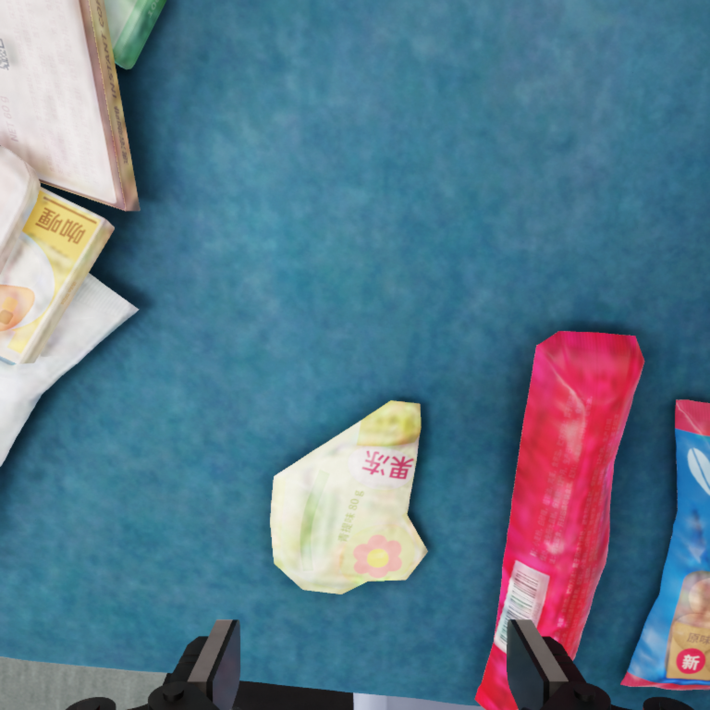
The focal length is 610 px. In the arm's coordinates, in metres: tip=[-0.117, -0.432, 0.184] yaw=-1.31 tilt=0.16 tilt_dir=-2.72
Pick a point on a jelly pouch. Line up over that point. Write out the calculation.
Jelly pouch: at (369, 479)
Spot straight below the gripper: (359, 476)
Gap right in the image ≈ 0.006 m
Gap up in the image ≈ -0.002 m
Image right, in the arm's axes = (cos(yaw), sin(yaw)) = (cos(-1.31), sin(-1.31)) = (0.258, -0.966)
Image up, in the arm's axes = (-sin(yaw), cos(yaw)) = (0.966, 0.258)
Move = gap right × image right + gap up × image up = 0.006 × (0.258, -0.966) + (-0.002) × (0.966, 0.258) = (0.000, -0.006) m
Target = tip + move = (-0.117, -0.432) + (0.000, -0.006) = (-0.117, -0.438) m
Length of the move = √(0.000² + (-0.006)²) = 0.006 m
Lined up before the move (within 0.02 m)? 0.006 < 0.02, so yes
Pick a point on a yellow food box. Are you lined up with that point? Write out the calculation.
Yellow food box: at (45, 269)
Spot straight below the gripper: (359, 476)
Gap right in the image ≈ -0.143 m
Gap up in the image ≈ 0.114 m
Image right, in the arm's axes = (cos(yaw), sin(yaw)) = (cos(-1.31), sin(-1.31)) = (0.258, -0.966)
Image up, in the arm's axes = (-sin(yaw), cos(yaw)) = (0.966, 0.258)
Move = gap right × image right + gap up × image up = -0.143 × (0.258, -0.966) + 0.114 × (0.966, 0.258) = (0.073, 0.168) m
Target = tip + move = (-0.117, -0.432) + (0.073, 0.168) = (-0.044, -0.264) m
Length of the move = √(0.073² + 0.168²) = 0.183 m
Lined up (within 0.02 m)? 0.183 ≥ 0.02, so no
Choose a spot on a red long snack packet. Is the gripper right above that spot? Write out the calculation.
Red long snack packet: at (561, 507)
Spot straight below the gripper: (359, 476)
Gap right in the image ≈ 0.104 m
Gap up in the image ≈ -0.007 m
Image right, in the arm's axes = (cos(yaw), sin(yaw)) = (cos(-1.31), sin(-1.31)) = (0.258, -0.966)
Image up, in the arm's axes = (-sin(yaw), cos(yaw)) = (0.966, 0.258)
Move = gap right × image right + gap up × image up = 0.104 × (0.258, -0.966) + (-0.007) × (0.966, 0.258) = (0.020, -0.102) m
Target = tip + move = (-0.117, -0.432) + (0.020, -0.102) = (-0.097, -0.534) m
Length of the move = √(0.020² + (-0.102)²) = 0.104 m
Lined up (within 0.02 m)? 0.104 ≥ 0.02, so no
